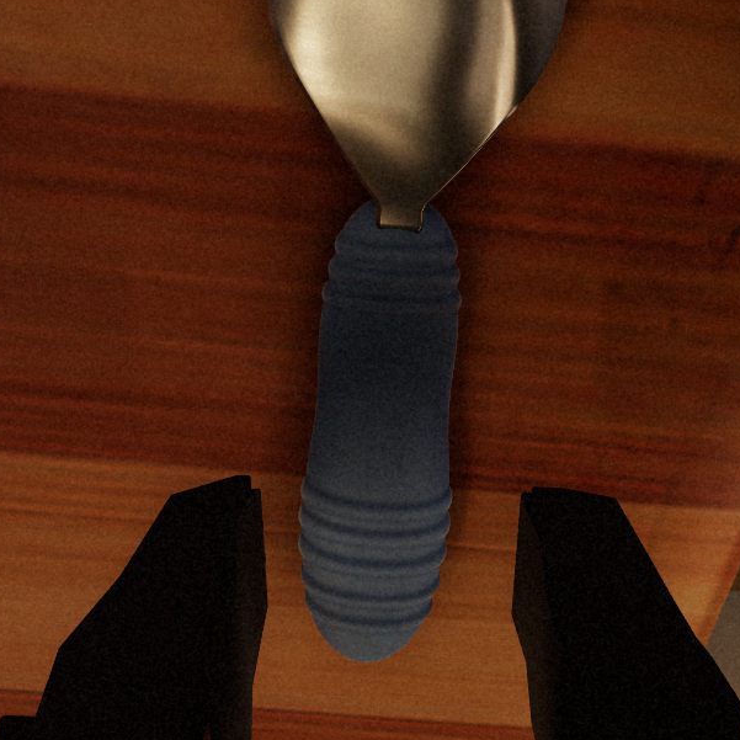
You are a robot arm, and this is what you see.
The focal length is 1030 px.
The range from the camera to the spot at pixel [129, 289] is 15 cm.
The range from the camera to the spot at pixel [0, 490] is 17 cm.
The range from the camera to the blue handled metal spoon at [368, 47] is 11 cm.
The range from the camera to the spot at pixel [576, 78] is 13 cm.
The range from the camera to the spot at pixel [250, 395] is 15 cm.
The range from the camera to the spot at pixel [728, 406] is 15 cm.
